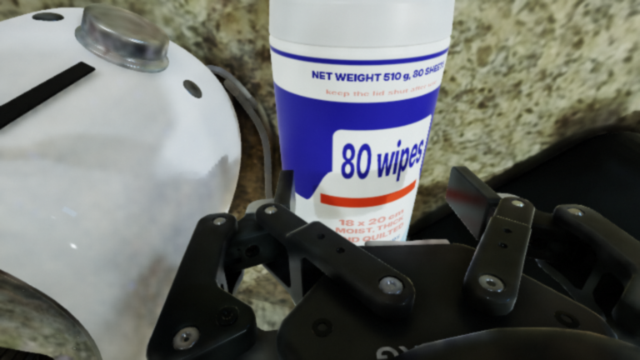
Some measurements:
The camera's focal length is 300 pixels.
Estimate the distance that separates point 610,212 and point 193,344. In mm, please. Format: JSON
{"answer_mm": 308}
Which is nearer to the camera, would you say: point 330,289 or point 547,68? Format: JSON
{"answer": "point 330,289"}
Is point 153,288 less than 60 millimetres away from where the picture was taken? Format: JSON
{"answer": false}
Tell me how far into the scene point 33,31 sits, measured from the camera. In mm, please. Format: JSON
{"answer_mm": 148}
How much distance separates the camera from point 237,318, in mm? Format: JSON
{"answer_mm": 72}
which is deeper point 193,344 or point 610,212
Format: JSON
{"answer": "point 610,212"}
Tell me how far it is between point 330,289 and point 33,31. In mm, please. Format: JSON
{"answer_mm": 190}
